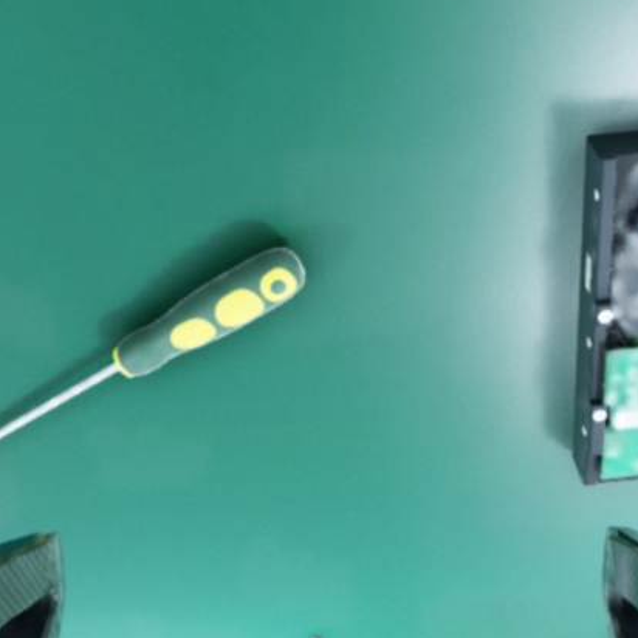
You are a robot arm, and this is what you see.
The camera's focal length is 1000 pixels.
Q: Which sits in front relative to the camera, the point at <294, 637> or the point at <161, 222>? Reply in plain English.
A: The point at <161, 222>, I think.
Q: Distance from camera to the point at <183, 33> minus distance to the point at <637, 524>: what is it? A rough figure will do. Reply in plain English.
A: Just about -12 cm.
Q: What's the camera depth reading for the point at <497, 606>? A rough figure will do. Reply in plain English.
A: 46 cm, roughly.
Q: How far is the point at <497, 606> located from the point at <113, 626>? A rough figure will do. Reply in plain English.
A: My estimate is 17 cm.
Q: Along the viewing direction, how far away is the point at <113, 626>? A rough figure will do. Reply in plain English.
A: The camera is 46 cm from the point at <113, 626>.
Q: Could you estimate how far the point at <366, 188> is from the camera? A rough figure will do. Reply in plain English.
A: Somewhere near 35 cm.
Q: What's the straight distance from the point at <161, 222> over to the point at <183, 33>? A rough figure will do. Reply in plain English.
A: Best guess: 7 cm.
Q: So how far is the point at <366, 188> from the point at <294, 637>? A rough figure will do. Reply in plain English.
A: Around 23 cm, point to point.
